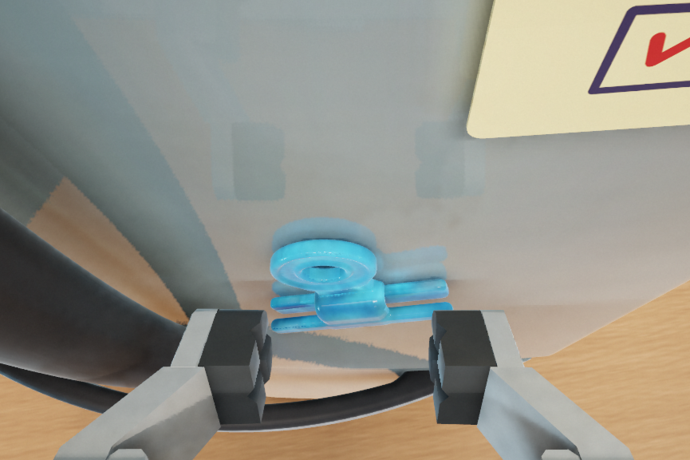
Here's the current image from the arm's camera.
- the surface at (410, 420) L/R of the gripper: right
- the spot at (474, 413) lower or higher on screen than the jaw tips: lower
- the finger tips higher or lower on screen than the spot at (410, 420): higher
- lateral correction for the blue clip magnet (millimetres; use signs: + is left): -2
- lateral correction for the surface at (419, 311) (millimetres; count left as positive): -18
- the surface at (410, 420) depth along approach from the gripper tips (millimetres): 187
